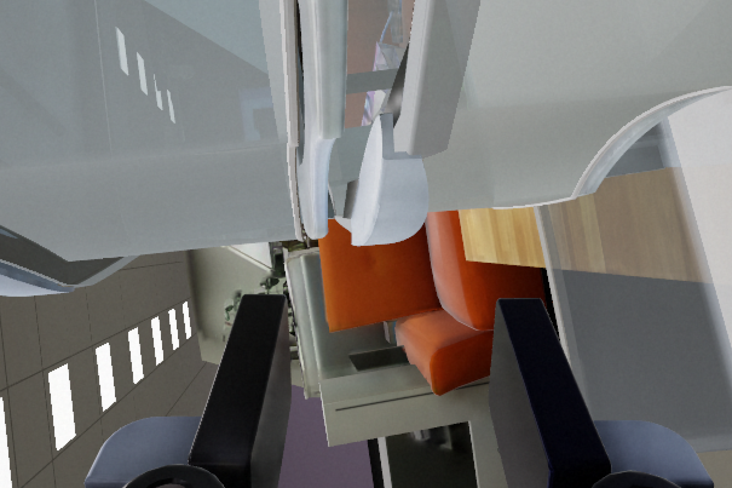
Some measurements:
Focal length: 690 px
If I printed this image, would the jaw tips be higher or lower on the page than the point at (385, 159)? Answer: lower
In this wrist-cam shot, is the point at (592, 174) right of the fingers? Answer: yes
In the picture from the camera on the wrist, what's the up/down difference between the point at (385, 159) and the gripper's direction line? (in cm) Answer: up: 3 cm
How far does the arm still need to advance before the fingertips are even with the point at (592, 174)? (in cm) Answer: approx. 8 cm
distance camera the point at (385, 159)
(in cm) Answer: approx. 11 cm
